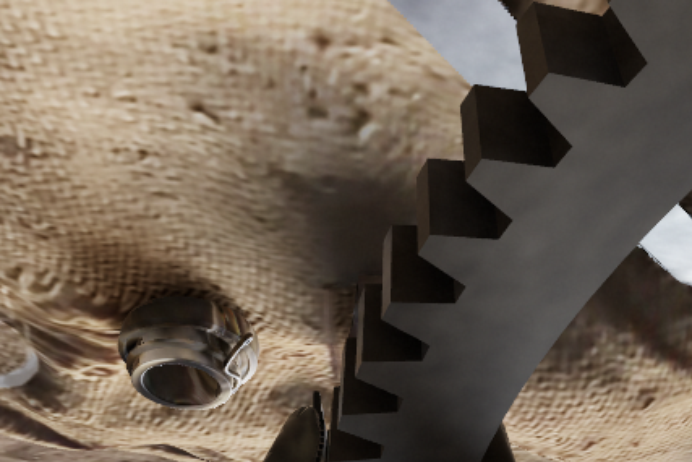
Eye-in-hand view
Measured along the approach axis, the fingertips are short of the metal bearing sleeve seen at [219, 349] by 16 centimetres.
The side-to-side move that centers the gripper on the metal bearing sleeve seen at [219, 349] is 7 centimetres to the left.
